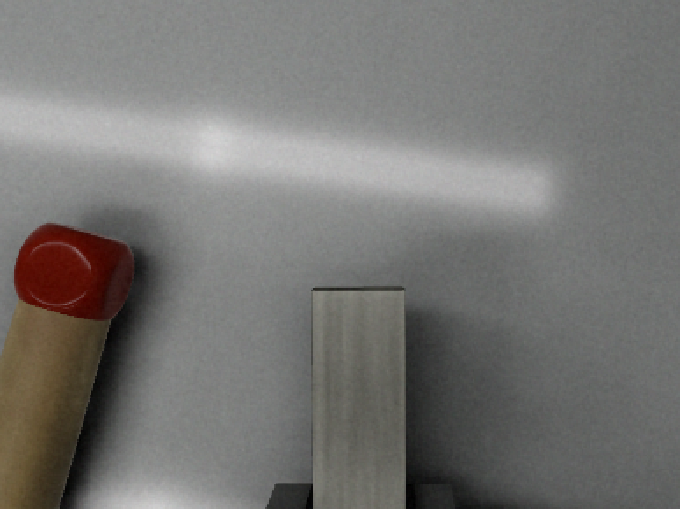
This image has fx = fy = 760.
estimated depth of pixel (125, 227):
121 mm
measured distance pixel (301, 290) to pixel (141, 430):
33 mm
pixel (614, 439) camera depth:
114 mm
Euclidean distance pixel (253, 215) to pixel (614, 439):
65 mm
